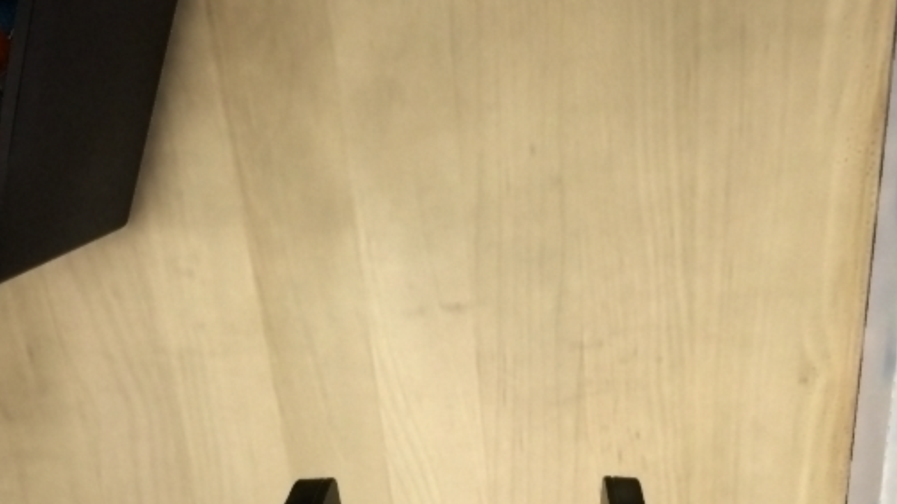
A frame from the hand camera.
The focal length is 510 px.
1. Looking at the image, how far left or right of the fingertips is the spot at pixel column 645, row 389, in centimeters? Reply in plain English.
Centering the tool tip on the spot at pixel column 645, row 389 calls for a sideways translation of 6.0 centimeters to the right.
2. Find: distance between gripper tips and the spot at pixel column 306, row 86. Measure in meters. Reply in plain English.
The spot at pixel column 306, row 86 lies roughly 0.152 meters from the fingertips.
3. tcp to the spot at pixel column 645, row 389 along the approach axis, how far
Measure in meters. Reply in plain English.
Moving straight along its axis, the tool tip reaches the level of the spot at pixel column 645, row 389 after 0.090 meters.
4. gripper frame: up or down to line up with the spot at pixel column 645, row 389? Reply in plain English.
In the end effector's frame, pointing straight at the spot at pixel column 645, row 389 requires the gripper to move down.
